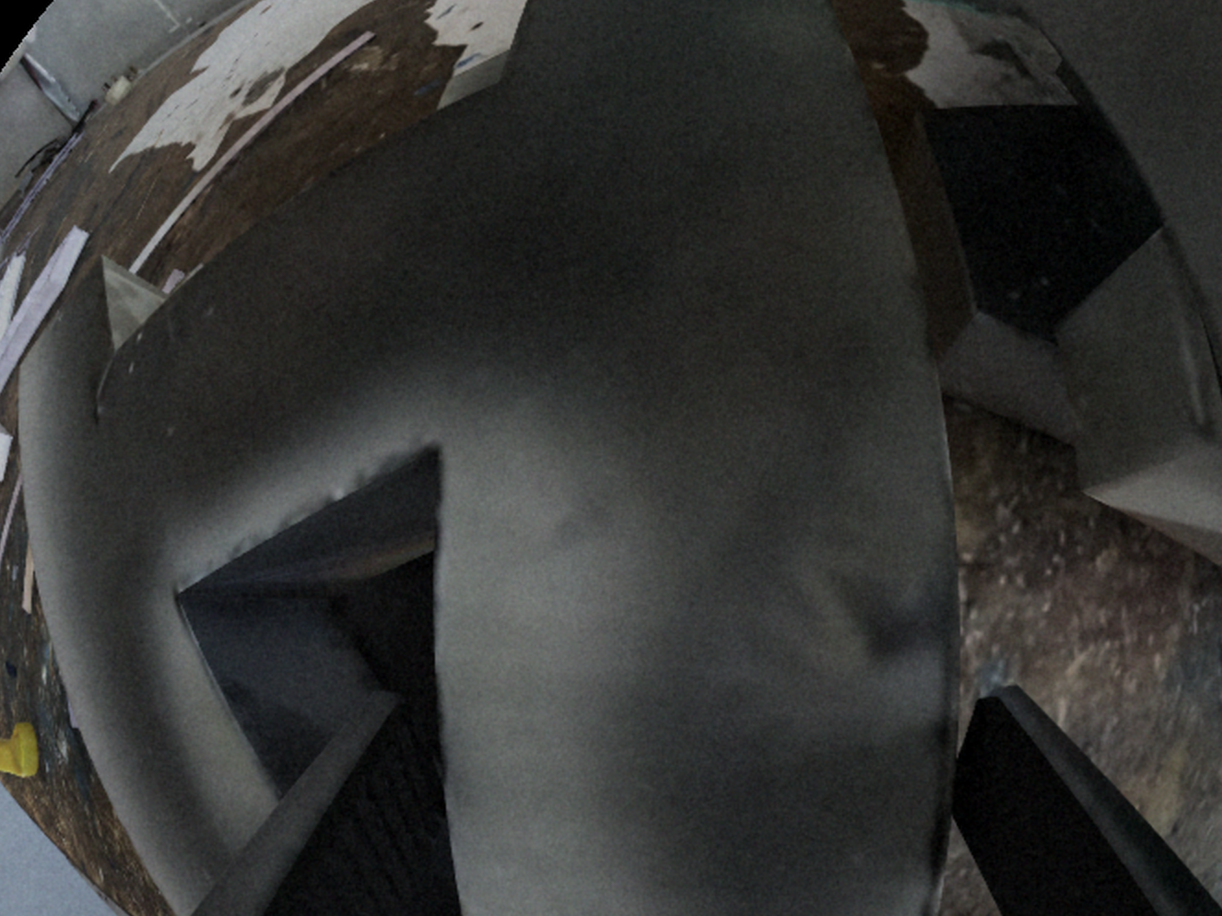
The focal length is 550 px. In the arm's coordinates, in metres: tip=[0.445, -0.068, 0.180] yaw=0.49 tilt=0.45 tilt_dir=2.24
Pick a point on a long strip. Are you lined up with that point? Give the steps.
Long strip: at (172, 220)
Spot straight below the gripper: (710, 651)
Gap right in the image ≈ -0.356 m
Gap up in the image ≈ 0.250 m
Image right, in the arm's axes = (cos(yaw), sin(yaw)) = (cos(0.49), sin(0.49)) = (0.882, 0.471)
Image up, in the arm's axes = (-sin(yaw), cos(yaw)) = (-0.471, 0.882)
Move = gap right × image right + gap up × image up = -0.356 × (0.882, 0.471) + 0.250 × (-0.471, 0.882) = (-0.432, 0.053) m
New position = tip + move = (0.445, -0.068) + (-0.432, 0.053) = (0.013, -0.015) m
Length of the move = √((-0.432)² + 0.053²) = 0.435 m
Lined up (within 0.02 m)? 0.435 ≥ 0.02, so no
